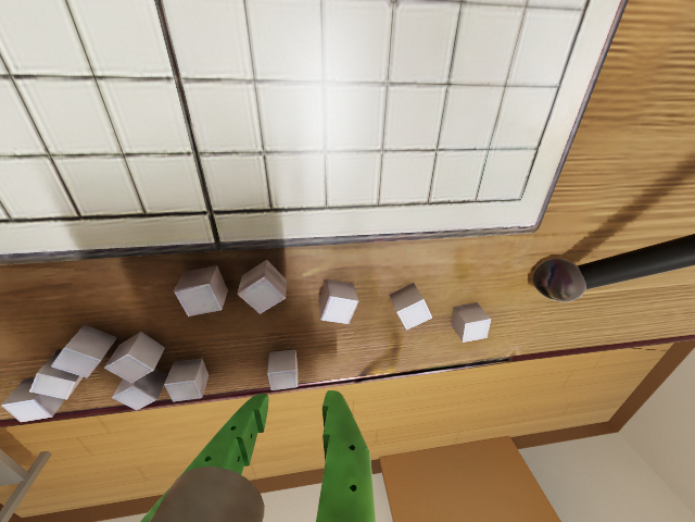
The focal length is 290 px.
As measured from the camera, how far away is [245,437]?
89 mm

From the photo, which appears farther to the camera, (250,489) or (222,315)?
(222,315)

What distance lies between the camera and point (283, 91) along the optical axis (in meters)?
0.061

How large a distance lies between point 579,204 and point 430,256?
0.057 meters

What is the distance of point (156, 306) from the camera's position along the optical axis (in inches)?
4.00

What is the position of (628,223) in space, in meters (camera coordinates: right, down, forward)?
(0.110, -0.015, 0.115)

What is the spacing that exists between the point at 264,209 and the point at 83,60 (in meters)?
0.042

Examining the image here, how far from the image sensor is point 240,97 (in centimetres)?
6.0

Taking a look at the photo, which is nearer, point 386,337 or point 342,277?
point 342,277

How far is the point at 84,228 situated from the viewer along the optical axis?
69mm

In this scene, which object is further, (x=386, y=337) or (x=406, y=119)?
(x=386, y=337)

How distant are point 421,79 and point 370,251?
0.054 m

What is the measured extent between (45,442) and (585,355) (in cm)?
254.5

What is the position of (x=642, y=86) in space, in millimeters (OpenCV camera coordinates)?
(88, -52, 88)

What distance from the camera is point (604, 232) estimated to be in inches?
4.53

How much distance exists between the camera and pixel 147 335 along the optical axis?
0.107 m

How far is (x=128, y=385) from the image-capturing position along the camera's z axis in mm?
107
